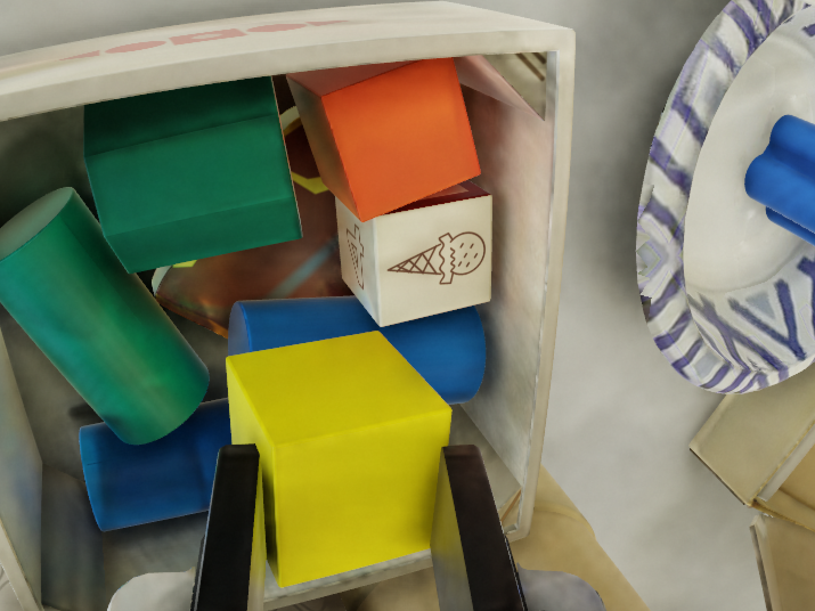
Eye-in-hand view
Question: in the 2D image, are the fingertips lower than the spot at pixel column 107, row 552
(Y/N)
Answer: N

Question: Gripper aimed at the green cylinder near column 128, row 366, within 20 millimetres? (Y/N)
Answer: N

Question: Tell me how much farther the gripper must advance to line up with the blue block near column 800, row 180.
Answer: 114 millimetres

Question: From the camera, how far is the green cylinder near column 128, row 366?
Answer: 170 millimetres

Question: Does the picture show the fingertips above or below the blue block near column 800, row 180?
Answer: below

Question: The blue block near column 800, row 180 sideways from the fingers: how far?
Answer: right 156 millimetres

